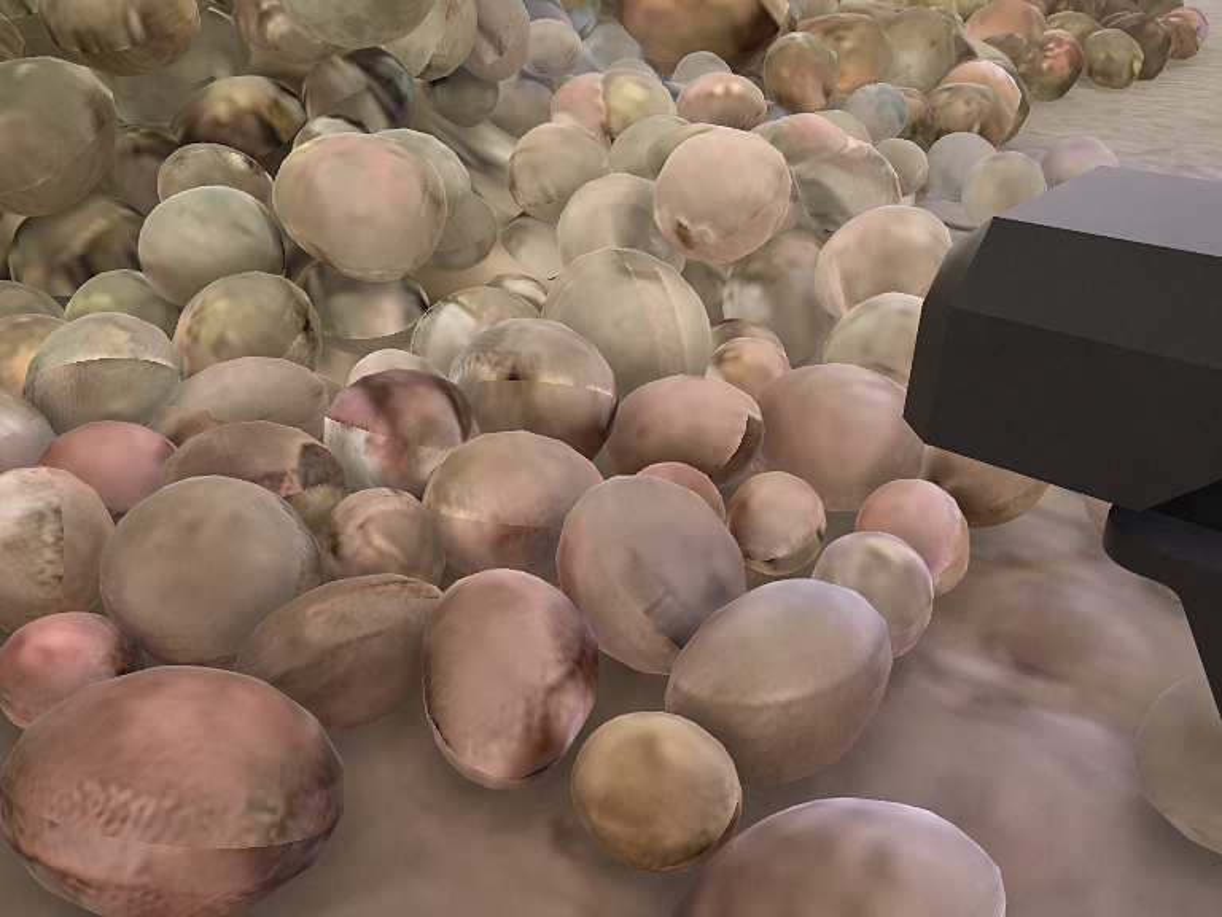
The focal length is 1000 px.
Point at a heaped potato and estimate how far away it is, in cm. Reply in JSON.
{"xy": [376, 209], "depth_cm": 34.1}
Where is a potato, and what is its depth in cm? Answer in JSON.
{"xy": [790, 707], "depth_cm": 20.0}
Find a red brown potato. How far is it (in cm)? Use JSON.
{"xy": [113, 833], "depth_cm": 16.3}
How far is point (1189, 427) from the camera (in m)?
0.11
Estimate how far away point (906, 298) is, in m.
0.34
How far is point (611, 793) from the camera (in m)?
0.19
